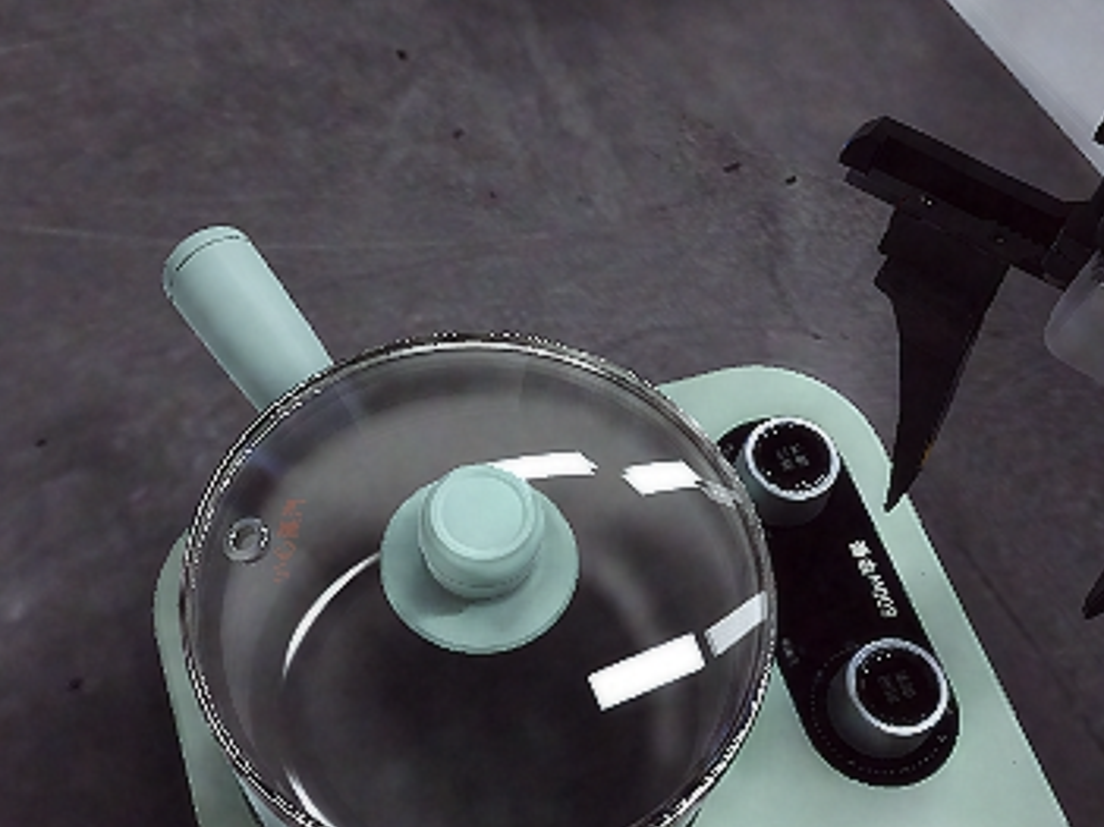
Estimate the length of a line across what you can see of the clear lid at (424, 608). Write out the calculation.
True span: about 15.5 cm
Endpoints: (179, 608), (773, 608)
Span in the image = 773 - 179 = 594 px
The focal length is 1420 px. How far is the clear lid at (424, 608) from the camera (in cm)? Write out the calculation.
Distance = focal length * true span / span in the image = 1420 * 15.5 / 594 = 37.1 cm
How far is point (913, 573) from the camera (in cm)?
47.8
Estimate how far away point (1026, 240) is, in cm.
34.5
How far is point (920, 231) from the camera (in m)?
0.342
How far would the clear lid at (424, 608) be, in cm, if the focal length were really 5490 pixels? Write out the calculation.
Distance = focal length * true span / span in the image = 5490 * 15.5 / 594 = 143.3 cm
